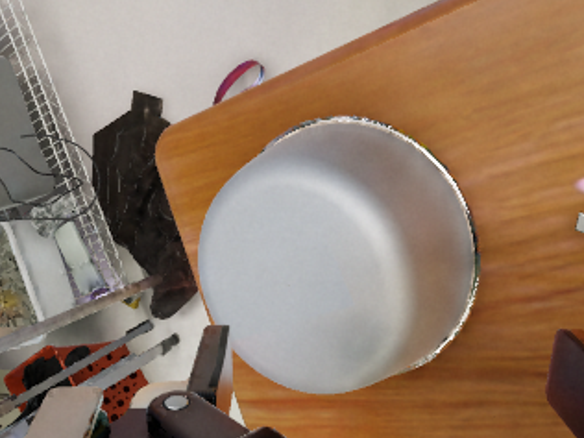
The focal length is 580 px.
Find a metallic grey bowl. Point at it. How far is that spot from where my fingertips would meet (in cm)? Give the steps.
Where the fingertips would meet: pixel (381, 337), depth ≈ 17.1 cm
Metallic grey bowl: pixel (355, 230), depth ≈ 19.8 cm
Ahead = object depth - fingertip depth = 19.8 - 17.1 = 2.7 cm
Right of the fingertips ≈ -0.3 cm
Down from the fingertips ≈ -3.4 cm
Straight-line distance = √(ahead² + right² + down²) = √(2.7² + (-0.3)² + (-3.4)²) = 4.4 cm
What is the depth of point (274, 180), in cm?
21.0
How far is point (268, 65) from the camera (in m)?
1.096
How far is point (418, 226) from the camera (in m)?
0.201
